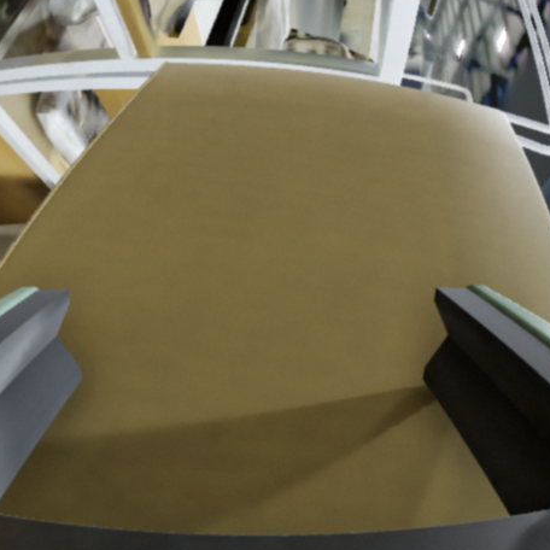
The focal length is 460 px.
(1) Measure the straight-line distance from point (212,440) to point (134,276). (Unit: inches)
Solution: About 2.0 inches.
(2) Estimate the true distance between point (528,252) and point (205,393). (Unit: inches)
Solution: It's about 4.2 inches.
(3) Distance of point (425,434) from camera < 7.5 inches?
Solution: Yes
(4) Can you tell how far point (528,252) is from the camera, in inches?
Solution: It's 5.1 inches away.
(5) farther from camera: point (134,276) than point (212,440)?
Solution: Yes
(6) Say how far point (52,390) is from point (352,135). (Unit: inches)
Solution: Roughly 5.3 inches.
(7) which one closer to camera, point (352,135) or point (52,390)?
Solution: Pretty sure it's point (52,390).
